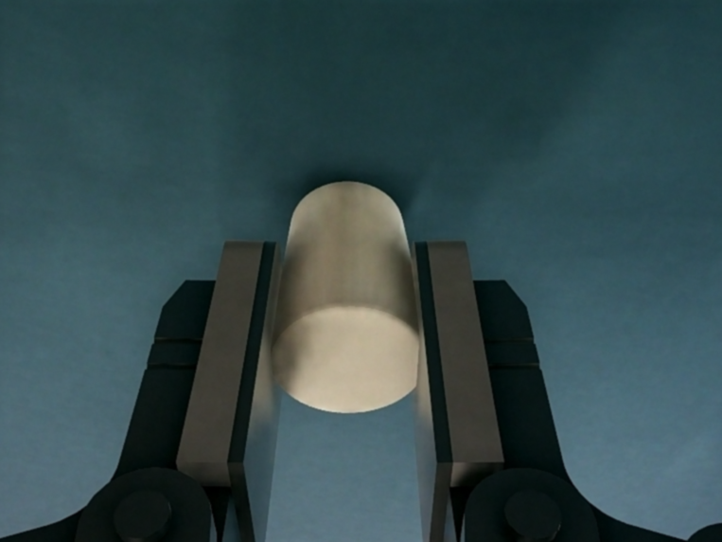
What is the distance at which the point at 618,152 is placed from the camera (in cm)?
12.1

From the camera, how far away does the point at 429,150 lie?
12.1 centimetres

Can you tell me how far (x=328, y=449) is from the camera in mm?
167

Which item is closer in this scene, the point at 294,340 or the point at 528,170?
the point at 294,340

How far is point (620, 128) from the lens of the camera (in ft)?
0.389

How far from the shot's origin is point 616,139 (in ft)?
0.393

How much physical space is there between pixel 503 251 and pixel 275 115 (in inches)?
1.66

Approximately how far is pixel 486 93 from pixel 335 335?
0.040 meters

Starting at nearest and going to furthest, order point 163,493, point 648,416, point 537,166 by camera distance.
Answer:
point 163,493 < point 537,166 < point 648,416

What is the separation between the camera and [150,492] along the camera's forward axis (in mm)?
77

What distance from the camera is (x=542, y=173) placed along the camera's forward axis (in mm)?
124

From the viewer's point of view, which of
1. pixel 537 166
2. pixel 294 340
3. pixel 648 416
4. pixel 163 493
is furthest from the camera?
pixel 648 416

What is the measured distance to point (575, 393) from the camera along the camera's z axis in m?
0.156

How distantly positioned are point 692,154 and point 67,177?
3.56 inches

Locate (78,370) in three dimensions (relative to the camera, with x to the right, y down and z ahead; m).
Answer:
(-0.050, 0.018, 0.151)

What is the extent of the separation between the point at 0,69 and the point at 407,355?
0.065 m

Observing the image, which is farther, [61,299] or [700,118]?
[61,299]

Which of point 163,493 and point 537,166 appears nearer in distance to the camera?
point 163,493

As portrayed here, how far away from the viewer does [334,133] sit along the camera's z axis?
119mm

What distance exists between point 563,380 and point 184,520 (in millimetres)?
93

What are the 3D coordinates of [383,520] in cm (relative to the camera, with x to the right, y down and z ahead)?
(0.5, 5.4, 18.3)

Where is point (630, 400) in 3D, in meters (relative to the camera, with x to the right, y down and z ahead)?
(0.050, 0.024, 0.158)
